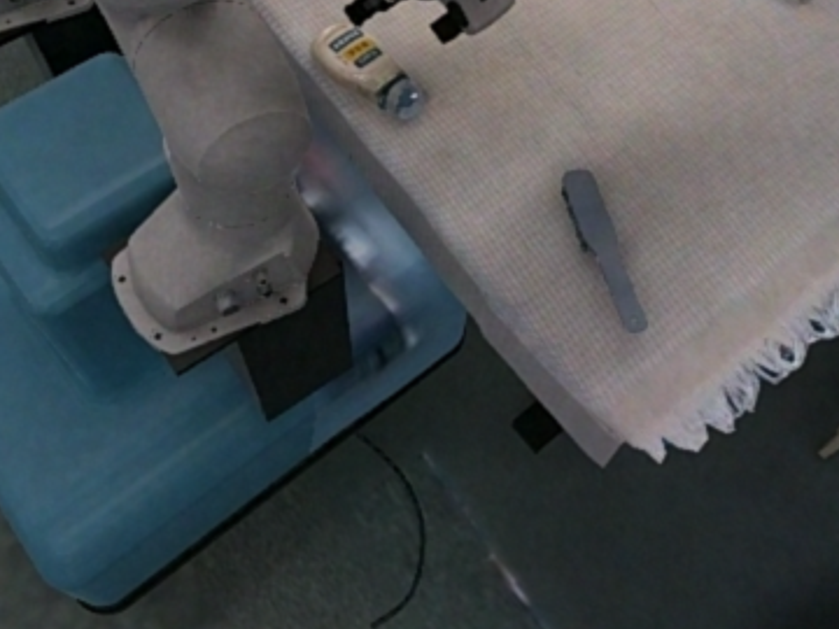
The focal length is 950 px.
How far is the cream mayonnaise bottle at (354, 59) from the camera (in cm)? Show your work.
Actual size ~ 7.4 cm
Edges: (335, 83), (374, 38)
Size in pixels = sqrt((374 - 335)**2 + (83 - 38)**2) = 60 px
Distance from the camera = focal length * actual size / size in pixels = 950 * 7.4 / 60 = 117.2 cm
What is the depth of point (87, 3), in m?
1.190
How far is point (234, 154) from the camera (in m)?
0.683
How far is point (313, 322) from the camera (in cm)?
113.4
